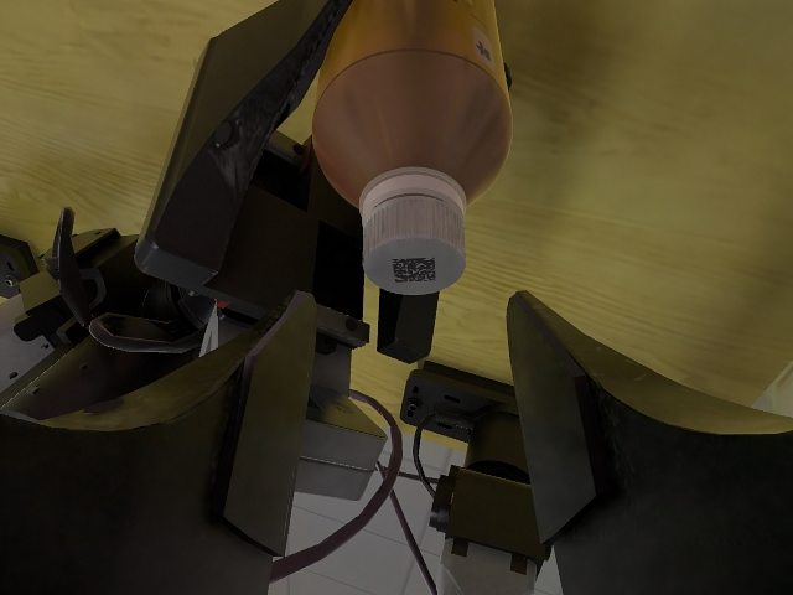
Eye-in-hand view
pixel 689,187 sideways distance from gripper ... Right by 0.186 m.
pixel 616,345 left-right relation to gripper ... Right.
pixel 758,206 left-right offset from the gripper axis ... Right by 0.228 m.
